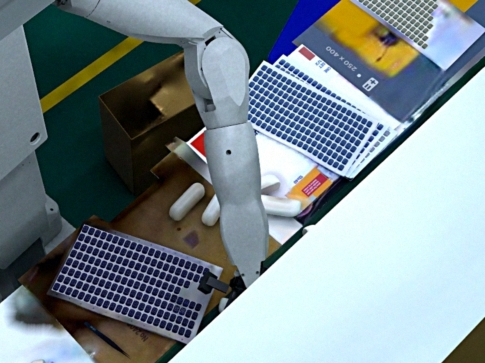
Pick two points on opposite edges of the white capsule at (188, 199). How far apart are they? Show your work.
True span ≈ 10.8 cm
Edges: (171, 217), (203, 185)
Apparent span = sqrt((203 - 171)^2 + (217 - 185)^2) = 45 px
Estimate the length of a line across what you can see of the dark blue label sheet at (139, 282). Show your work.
True span ≈ 35.3 cm
Edges: (65, 256), (206, 306)
Apparent span = sqrt((206 - 65)^2 + (306 - 256)^2) = 150 px
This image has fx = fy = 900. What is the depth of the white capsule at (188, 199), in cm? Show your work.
Depth = focal length * true span / apparent span = 900 * 10.8 / 45 = 216.0 cm
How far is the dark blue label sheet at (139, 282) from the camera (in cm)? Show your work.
Depth = focal length * true span / apparent span = 900 * 35.3 / 150 = 211.8 cm
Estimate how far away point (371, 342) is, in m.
1.407
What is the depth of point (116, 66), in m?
3.256
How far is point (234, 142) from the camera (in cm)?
176.1
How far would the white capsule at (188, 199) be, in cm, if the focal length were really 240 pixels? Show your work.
Depth = focal length * true span / apparent span = 240 * 10.8 / 45 = 57.6 cm
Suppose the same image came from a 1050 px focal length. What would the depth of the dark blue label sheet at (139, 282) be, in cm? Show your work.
Depth = focal length * true span / apparent span = 1050 * 35.3 / 150 = 247.1 cm
